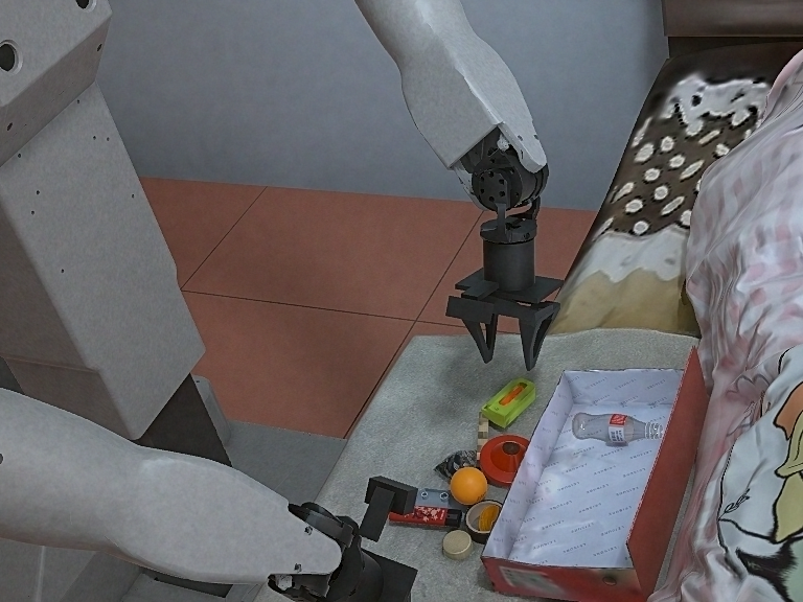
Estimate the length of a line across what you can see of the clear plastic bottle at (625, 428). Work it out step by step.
True size ≈ 10.2 cm
Edge pixels: (571, 427), (663, 429)
Size in pixels = √((663 - 571)² + (429 - 427)²) = 92 px
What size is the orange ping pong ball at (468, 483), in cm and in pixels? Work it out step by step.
True size ≈ 4.0 cm
Edge pixels: (468, 467), (468, 504)
Size in pixels = 504 - 467 = 37 px
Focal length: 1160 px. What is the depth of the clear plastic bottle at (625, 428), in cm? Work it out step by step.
Depth = focal length · true size / size in pixels = 1160 · 10.2 / 92 = 128.6 cm
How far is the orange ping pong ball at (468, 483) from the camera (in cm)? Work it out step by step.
Depth = focal length · true size / size in pixels = 1160 · 4.0 / 37 = 125.4 cm
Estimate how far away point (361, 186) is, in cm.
275.4
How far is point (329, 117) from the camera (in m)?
2.652
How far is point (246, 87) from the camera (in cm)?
269.9
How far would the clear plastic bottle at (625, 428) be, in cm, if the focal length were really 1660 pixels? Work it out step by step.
Depth = focal length · true size / size in pixels = 1660 · 10.2 / 92 = 184.0 cm
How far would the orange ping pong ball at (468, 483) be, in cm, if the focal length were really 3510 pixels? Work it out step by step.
Depth = focal length · true size / size in pixels = 3510 · 4.0 / 37 = 379.5 cm
